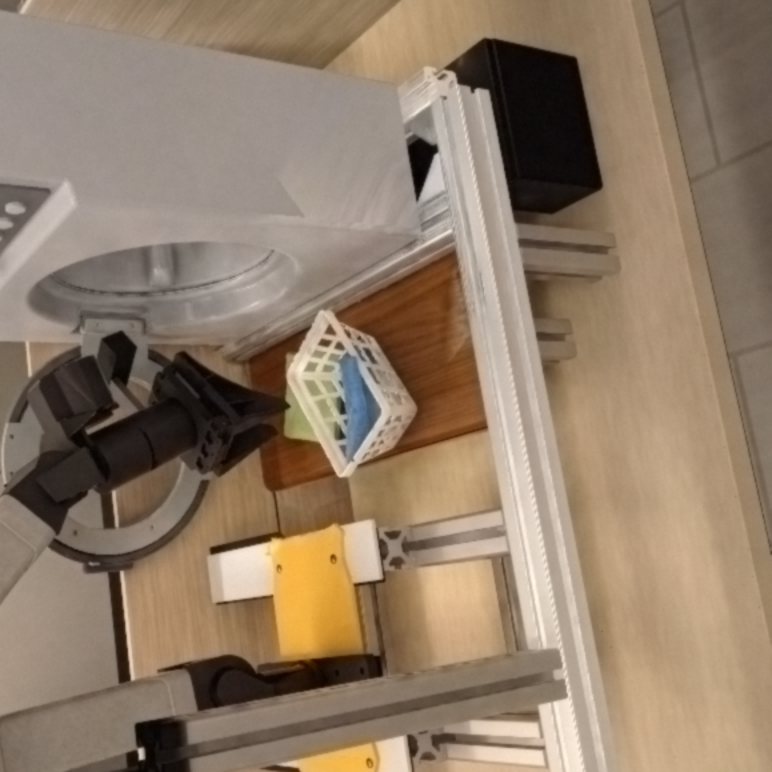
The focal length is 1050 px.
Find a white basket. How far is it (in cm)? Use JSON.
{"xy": [398, 399], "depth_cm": 106.1}
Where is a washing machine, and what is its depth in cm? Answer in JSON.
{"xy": [30, 119], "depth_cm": 78.9}
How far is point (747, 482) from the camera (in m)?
0.896
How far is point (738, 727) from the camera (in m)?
0.887
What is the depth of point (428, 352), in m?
1.024
